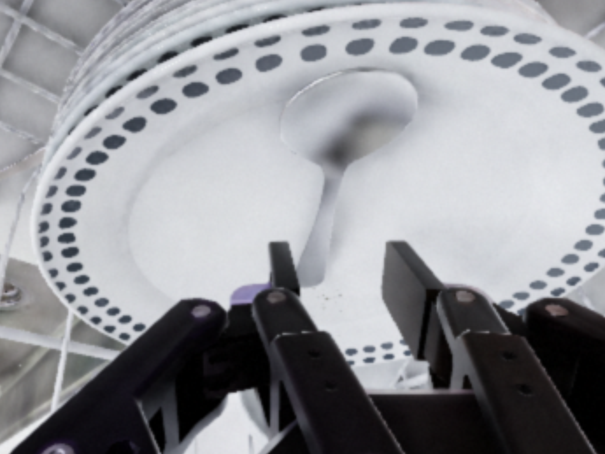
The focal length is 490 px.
depth from camera for the utensil @ (348,116)
In millimetres, please.
178

depth from camera for point (137,67)
In millimetres, please.
154

depth from camera for point (551,139)
In millimetres, please.
196

depth from camera for point (407,428)
In millimetres, please.
89

depth from camera for point (123,262)
In millimetres, please.
232

